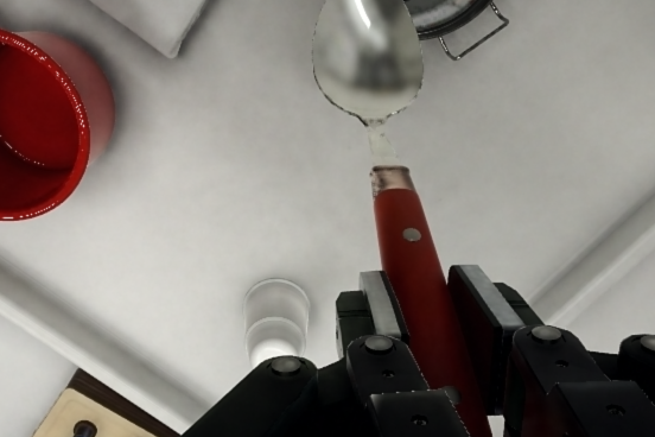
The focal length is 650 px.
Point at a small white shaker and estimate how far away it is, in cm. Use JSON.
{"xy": [271, 310], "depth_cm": 38.7}
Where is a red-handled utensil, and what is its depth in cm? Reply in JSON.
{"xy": [377, 52], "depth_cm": 24.1}
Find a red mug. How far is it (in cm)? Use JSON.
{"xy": [53, 114], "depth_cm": 37.9}
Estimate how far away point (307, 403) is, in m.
0.115
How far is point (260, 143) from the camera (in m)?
0.386
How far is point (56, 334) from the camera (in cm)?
41.3
